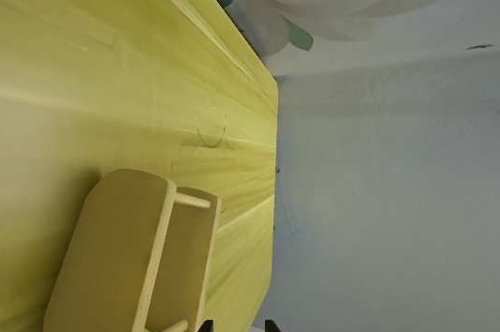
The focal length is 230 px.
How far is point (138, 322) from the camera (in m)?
0.116
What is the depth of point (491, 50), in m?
0.450
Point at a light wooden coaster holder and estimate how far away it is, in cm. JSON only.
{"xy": [169, 240], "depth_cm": 19.7}
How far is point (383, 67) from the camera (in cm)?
55.8
